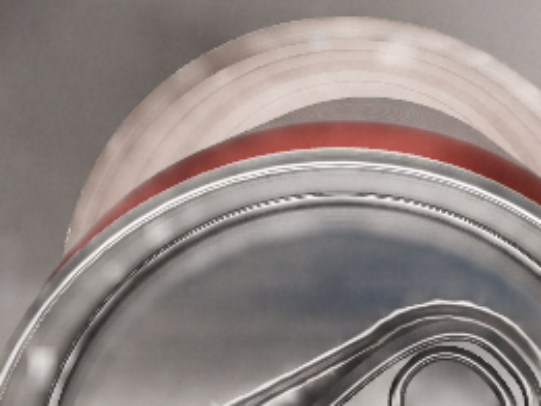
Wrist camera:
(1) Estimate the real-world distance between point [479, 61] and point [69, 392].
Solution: 4.6 inches
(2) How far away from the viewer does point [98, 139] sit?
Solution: 13.0 inches
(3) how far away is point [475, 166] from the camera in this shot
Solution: 3.9 inches
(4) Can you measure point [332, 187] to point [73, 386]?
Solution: 1.0 inches
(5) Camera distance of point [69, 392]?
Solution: 3.9 inches
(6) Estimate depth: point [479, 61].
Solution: 7.9 inches
